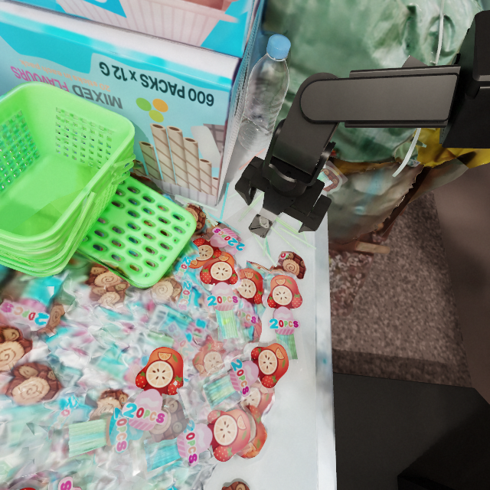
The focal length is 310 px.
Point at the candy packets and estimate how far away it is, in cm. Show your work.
Location: (132, 442)
Edges: (119, 411), (164, 430)
Span in pixels = sqrt((164 - 119)^2 + (430 - 411)^2) = 49 px
Actual span ≈ 5.8 cm
Depth = focal length * actual span / span in pixels = 310 * 5.8 / 49 = 36.7 cm
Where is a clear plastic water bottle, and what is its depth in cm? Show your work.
Location: (262, 109)
Edges: (245, 98), (281, 105)
Span in pixels = sqrt((281 - 245)^2 + (105 - 98)^2) = 37 px
Actual span ≈ 6.4 cm
Depth = focal length * actual span / span in pixels = 310 * 6.4 / 37 = 53.6 cm
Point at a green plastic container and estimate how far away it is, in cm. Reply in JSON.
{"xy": [117, 213], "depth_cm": 45.6}
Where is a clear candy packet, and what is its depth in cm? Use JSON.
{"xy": [71, 446], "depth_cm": 34.0}
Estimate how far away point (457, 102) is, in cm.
30.4
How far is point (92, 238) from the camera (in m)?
0.42
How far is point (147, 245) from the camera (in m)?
0.45
